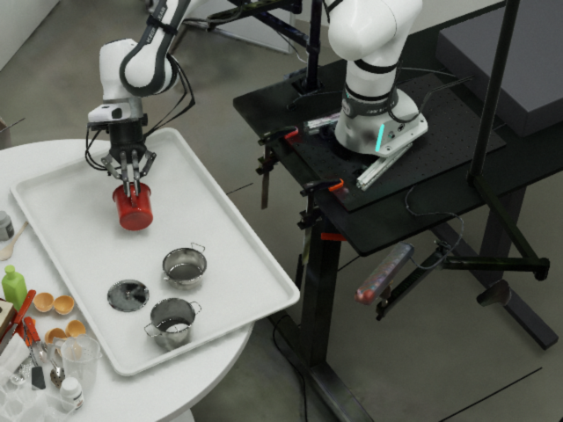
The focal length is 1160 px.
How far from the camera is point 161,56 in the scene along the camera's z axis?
2496mm

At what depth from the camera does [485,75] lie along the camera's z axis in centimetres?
288.5

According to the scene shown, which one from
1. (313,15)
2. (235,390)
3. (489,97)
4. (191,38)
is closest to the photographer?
(489,97)

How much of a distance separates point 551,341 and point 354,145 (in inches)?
42.24

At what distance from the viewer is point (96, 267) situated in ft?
8.746

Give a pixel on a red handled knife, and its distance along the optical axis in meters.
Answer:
[5,340], 2.496 meters

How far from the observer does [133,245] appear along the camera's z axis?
2.716 metres

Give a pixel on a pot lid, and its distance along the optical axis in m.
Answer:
(121, 300), 2.600 m

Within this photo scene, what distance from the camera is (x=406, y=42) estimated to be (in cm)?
309.4

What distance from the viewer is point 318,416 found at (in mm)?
3279

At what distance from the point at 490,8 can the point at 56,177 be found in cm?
127.8

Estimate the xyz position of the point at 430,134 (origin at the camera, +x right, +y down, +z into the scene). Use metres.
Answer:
(0.364, -0.188, 2.835)

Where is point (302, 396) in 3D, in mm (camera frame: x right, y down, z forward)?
(59, 530, 3324)

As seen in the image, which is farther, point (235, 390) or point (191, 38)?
point (191, 38)

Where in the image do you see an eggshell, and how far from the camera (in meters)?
(62,307), 2.584 meters

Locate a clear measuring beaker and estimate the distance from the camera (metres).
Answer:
(86, 369), 2.388 metres

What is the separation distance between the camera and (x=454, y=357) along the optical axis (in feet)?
11.277

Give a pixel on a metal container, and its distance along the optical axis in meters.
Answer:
(190, 270), 2.669 meters

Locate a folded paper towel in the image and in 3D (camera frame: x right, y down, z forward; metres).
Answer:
[9,360], at (-0.575, 0.315, 2.452)

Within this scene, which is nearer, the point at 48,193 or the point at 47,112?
the point at 48,193

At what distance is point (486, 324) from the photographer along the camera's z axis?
11.567 ft

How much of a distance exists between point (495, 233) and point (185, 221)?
1062 mm

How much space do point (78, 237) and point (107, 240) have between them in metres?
0.069
